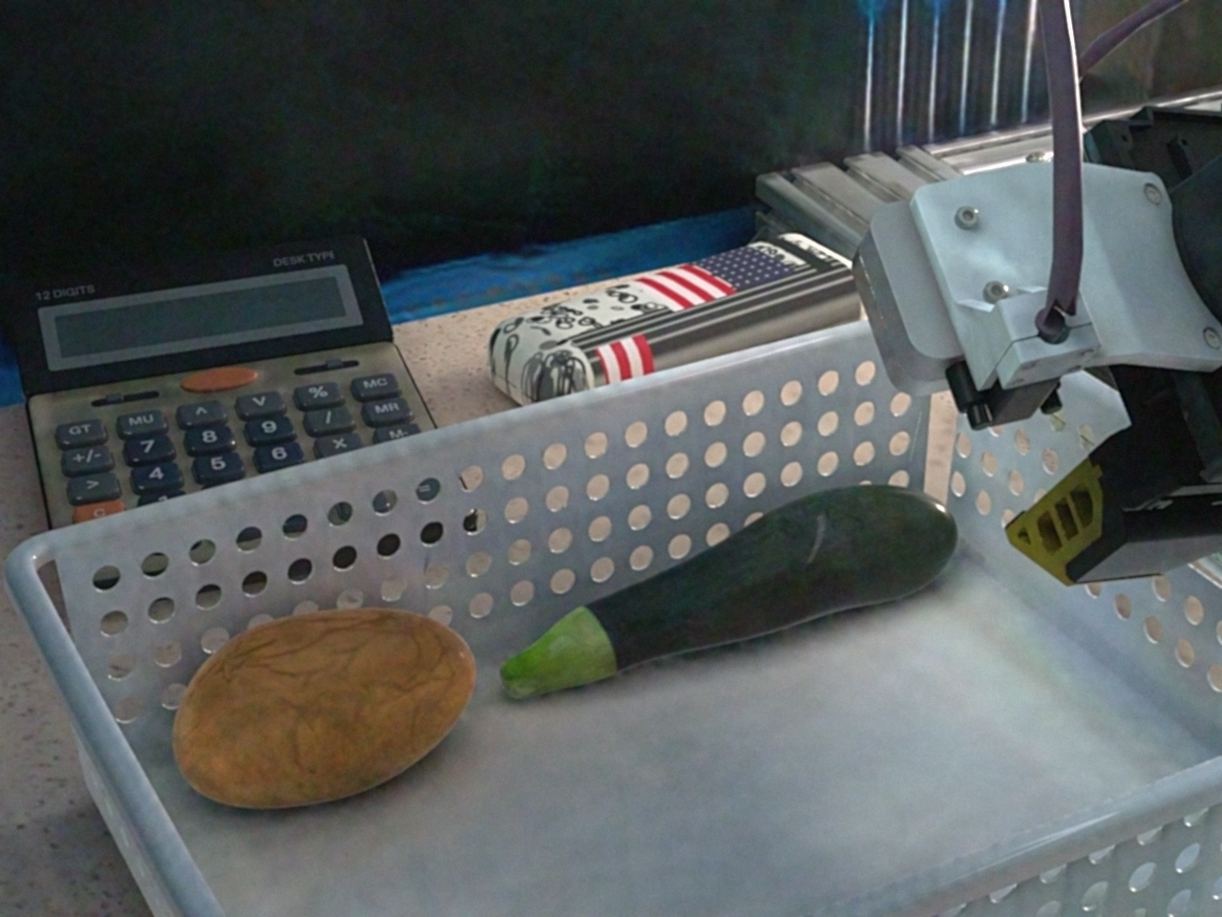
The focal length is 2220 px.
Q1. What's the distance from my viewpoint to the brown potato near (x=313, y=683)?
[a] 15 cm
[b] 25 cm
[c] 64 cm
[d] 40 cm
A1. c

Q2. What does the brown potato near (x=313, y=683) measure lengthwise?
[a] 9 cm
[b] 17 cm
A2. a

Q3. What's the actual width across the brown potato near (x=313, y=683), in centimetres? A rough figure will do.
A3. 6 cm.

